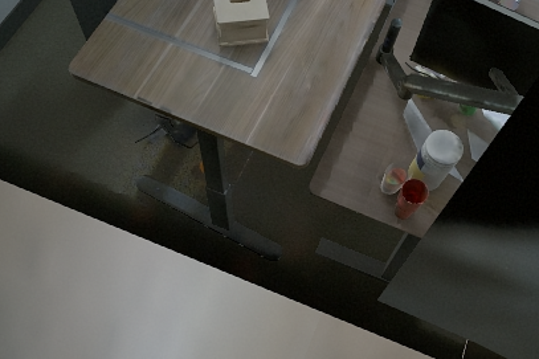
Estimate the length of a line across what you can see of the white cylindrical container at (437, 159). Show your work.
Actual size ≈ 10.2 cm
Endpoints: (421, 148), (451, 169)
Apparent size = √((451 - 421)² + (169 - 148)²) = 37 px
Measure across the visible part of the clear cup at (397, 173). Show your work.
Actual size ≈ 11.2 cm
Endpoints: (381, 190), (408, 163)
Apparent size = √((408 - 381)² + (190 - 163)²) = 38 px
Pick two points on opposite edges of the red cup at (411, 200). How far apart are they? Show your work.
Actual size ≈ 7.0 cm
Endpoints: (400, 191), (419, 207)
Apparent size = √((419 - 400)² + (207 - 191)²) = 25 px
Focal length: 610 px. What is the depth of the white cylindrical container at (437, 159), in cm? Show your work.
Distance = focal length × actual size / apparent size = 610 × 10.2 / 37 = 168.2 cm
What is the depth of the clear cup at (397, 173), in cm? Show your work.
Distance = focal length × actual size / apparent size = 610 × 11.2 / 38 = 179.8 cm
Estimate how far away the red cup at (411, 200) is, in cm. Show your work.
Distance = focal length × actual size / apparent size = 610 × 7.0 / 25 = 170.8 cm
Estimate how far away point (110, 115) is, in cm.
267.7
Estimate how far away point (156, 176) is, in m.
2.58
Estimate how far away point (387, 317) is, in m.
2.42
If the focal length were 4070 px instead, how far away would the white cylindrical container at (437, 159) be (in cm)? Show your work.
Distance = focal length × actual size / apparent size = 4070 × 10.2 / 37 = 1122.0 cm
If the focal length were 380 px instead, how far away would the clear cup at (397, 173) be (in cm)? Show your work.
Distance = focal length × actual size / apparent size = 380 × 11.2 / 38 = 112.0 cm
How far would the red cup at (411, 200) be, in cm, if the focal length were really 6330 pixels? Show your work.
Distance = focal length × actual size / apparent size = 6330 × 7.0 / 25 = 1772.4 cm
